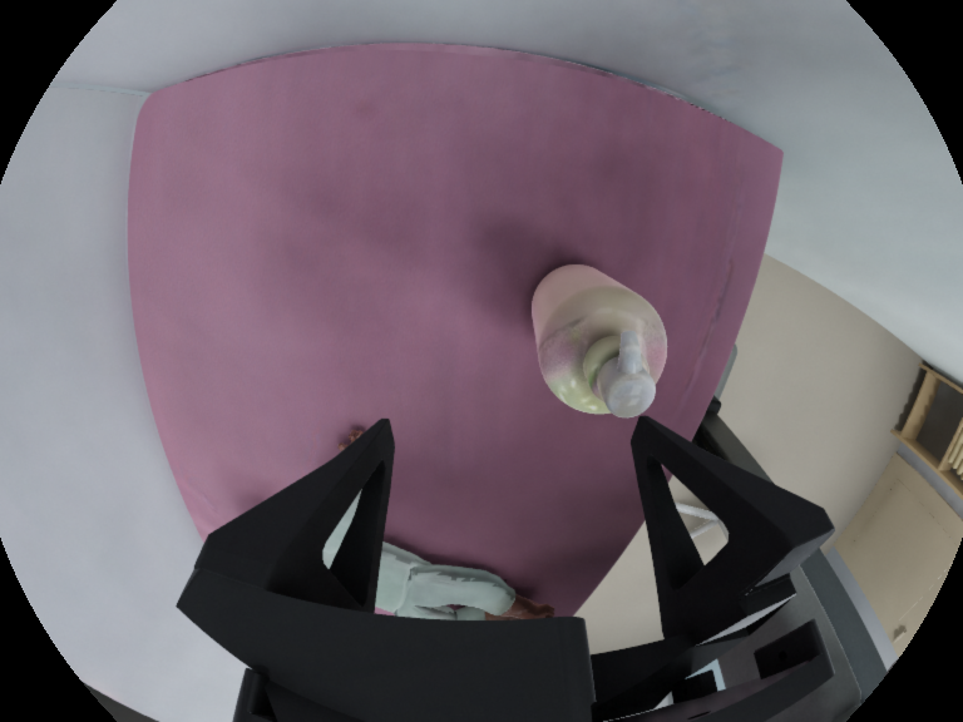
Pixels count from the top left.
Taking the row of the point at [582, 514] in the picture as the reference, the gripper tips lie above it.
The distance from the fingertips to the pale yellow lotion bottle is 3.2 inches.
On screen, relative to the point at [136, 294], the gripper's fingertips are lower.
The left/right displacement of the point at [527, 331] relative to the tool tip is 1.2 inches to the right.
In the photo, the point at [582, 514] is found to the right of the gripper.
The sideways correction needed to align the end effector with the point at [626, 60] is 4.3 inches to the right.
